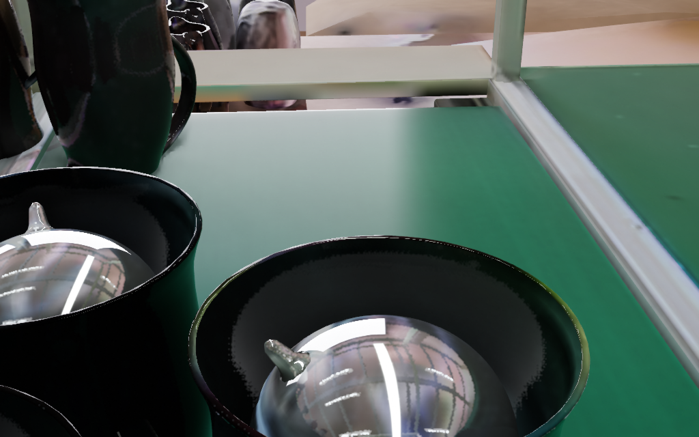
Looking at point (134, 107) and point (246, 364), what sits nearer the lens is point (246, 364).
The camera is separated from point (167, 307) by 32.5 cm.
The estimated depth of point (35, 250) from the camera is 34.0 cm.
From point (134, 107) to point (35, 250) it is 44.8 cm.
